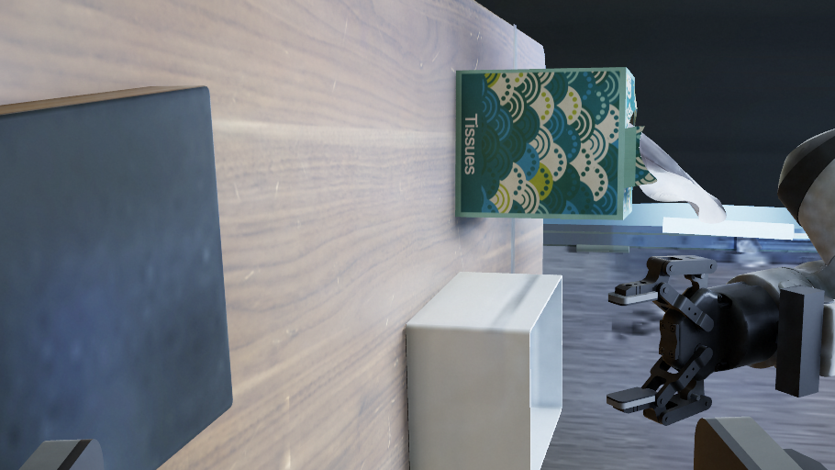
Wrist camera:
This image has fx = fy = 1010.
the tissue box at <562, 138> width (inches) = 5.4
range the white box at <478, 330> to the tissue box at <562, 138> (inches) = 7.3
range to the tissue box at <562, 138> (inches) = 29.3
